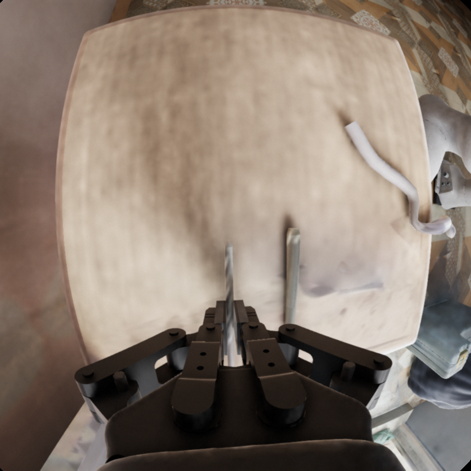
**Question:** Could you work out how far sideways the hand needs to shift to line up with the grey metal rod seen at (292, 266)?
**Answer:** Right by 1.8 inches

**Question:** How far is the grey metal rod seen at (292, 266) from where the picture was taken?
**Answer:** ~6.2 inches

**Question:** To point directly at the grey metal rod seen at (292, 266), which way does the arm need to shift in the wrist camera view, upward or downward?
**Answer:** Up

